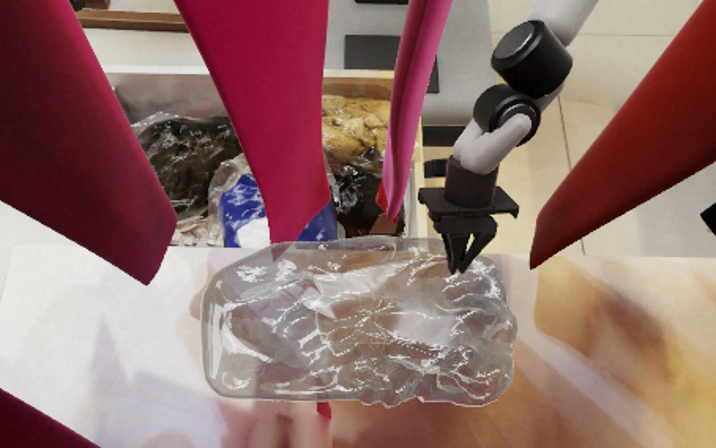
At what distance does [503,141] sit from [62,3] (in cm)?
42.1

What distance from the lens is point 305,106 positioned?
1.803 ft

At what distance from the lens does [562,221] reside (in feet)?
2.18

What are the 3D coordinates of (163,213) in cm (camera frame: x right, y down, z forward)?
(-22.6, -1.2, 65.8)

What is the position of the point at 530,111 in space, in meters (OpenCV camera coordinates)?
(0.177, -0.116, 0.609)

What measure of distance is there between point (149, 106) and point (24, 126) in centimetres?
82.0

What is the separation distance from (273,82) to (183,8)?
15.4 centimetres

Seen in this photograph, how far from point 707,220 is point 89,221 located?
2.329 ft

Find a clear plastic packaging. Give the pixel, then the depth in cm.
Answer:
(391, 338), 67.1 cm

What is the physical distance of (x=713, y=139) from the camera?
434 mm

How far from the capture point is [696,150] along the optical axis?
45.2cm

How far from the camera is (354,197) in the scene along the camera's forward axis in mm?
1025

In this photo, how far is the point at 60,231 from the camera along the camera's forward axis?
43.9cm

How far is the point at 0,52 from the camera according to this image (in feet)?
1.05

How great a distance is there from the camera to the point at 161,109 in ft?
3.74
